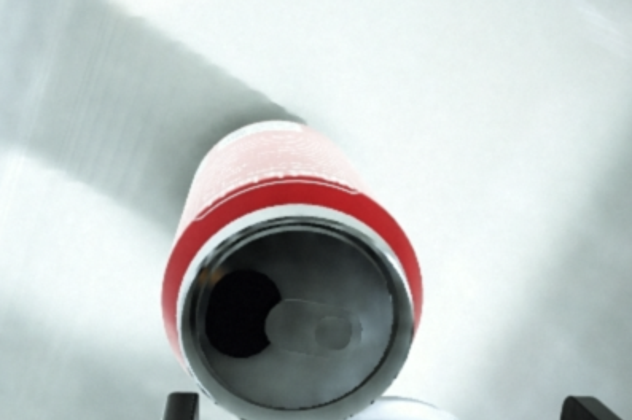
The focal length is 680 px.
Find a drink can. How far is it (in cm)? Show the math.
Pixel: (244, 272)
Edges: (180, 363), (383, 203)
Apparent size = sqrt((383 - 180)**2 + (363 - 203)**2) = 258 px
True size ~ 6.1 cm
Depth = focal length * true size / apparent size = 680 * 6.1 / 258 = 16.1 cm
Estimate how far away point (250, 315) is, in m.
0.159
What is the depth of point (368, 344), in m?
0.161
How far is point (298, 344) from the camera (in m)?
0.160
